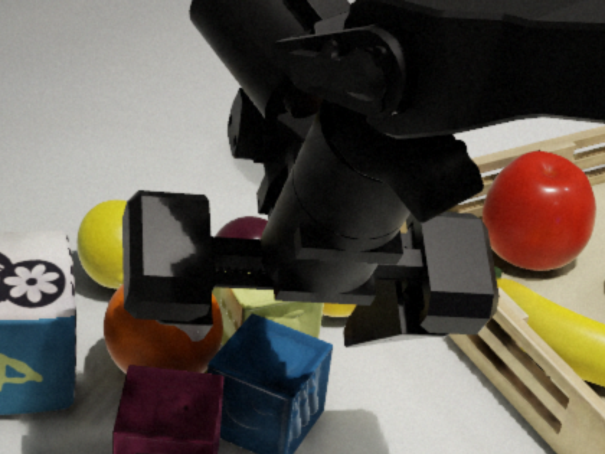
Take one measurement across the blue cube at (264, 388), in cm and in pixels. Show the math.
Real span ≈ 7.6 cm
Edge pixels: (241, 448), (289, 327)
Apparent span = √((289 - 241)² + (448 - 327)²) = 130 px
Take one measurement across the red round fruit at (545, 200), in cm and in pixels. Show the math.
Real span ≈ 8.1 cm
Edge pixels: (513, 265), (567, 158)
Apparent span = √((567 - 513)² + (265 - 158)²) = 120 px
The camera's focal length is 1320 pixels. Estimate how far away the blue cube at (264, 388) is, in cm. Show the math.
Depth = focal length · real span / apparent span = 1320 · 7.6 / 130 = 77.2 cm
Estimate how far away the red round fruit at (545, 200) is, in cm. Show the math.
Depth = focal length · real span / apparent span = 1320 · 8.1 / 120 = 89.1 cm
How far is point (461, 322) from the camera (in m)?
0.66
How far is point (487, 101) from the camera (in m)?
0.48
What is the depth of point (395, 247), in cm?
60.1
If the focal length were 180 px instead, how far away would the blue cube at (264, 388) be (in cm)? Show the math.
Depth = focal length · real span / apparent span = 180 · 7.6 / 130 = 10.5 cm
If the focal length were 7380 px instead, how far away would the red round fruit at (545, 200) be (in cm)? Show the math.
Depth = focal length · real span / apparent span = 7380 · 8.1 / 120 = 498.1 cm
